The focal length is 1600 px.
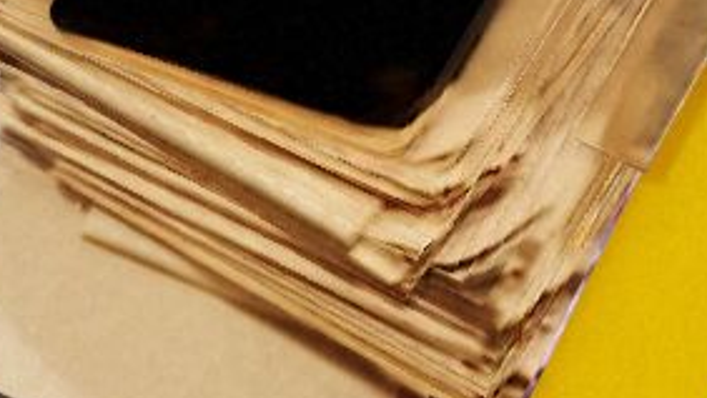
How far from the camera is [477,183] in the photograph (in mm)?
883

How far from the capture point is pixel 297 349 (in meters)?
0.956

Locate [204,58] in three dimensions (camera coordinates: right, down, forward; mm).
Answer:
(-82, -77, 882)

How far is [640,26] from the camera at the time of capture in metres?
0.956

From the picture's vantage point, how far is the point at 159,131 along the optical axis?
0.933m

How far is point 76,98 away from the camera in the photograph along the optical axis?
959 mm

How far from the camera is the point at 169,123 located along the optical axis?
36.45 inches

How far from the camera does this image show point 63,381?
38.17 inches

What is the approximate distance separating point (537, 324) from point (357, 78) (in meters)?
0.189

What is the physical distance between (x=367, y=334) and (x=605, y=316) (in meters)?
0.144

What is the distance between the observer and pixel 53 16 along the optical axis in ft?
2.991

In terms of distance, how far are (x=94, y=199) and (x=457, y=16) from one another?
28.1 cm

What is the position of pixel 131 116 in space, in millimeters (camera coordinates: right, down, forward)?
(-129, -48, 941)

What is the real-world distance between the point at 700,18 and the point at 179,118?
0.317m

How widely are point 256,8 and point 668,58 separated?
24.8 cm

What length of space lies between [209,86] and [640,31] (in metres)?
0.265

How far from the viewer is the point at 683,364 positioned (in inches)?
36.85

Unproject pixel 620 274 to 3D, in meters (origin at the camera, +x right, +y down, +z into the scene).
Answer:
(0.163, 0.046, 0.968)
